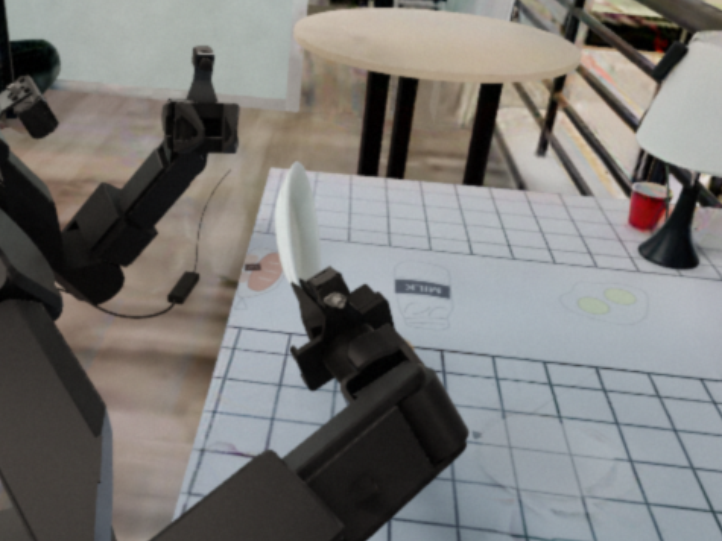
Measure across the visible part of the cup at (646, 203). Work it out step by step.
Actual size ≈ 9.7 cm
Endpoints: (643, 232), (650, 182)
Size in pixels = √((650 − 643)² + (232 − 182)²) = 50 px
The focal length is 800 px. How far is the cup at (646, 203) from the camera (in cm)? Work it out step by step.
Distance from the camera = focal length × actual size ÷ size in pixels = 800 × 9.7 ÷ 50 = 155.2 cm
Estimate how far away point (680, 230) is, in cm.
133.7
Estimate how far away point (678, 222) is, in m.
1.33
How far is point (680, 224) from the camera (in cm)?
133.4
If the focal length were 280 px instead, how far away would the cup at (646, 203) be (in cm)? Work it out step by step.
Distance from the camera = focal length × actual size ÷ size in pixels = 280 × 9.7 ÷ 50 = 54.3 cm
